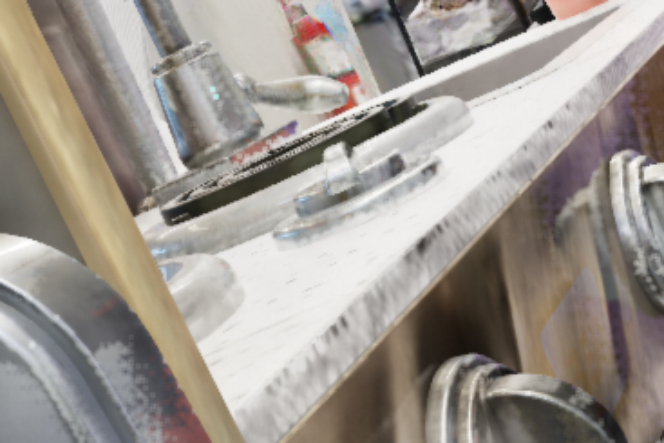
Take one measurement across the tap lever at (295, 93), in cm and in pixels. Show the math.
Physical span: about 5.8 cm
Edges: (248, 92), (348, 96)
Span in pixels = sqrt((348 - 248)^2 + (96 - 92)^2) = 100 px
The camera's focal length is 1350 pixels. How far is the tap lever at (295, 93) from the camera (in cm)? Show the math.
Depth = focal length * physical span / span in pixels = 1350 * 5.8 / 100 = 78.3 cm
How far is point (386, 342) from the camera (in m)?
0.265
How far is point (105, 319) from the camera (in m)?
0.139
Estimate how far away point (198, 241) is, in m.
0.447
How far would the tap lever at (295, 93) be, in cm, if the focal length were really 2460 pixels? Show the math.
Depth = focal length * physical span / span in pixels = 2460 * 5.8 / 100 = 142.7 cm
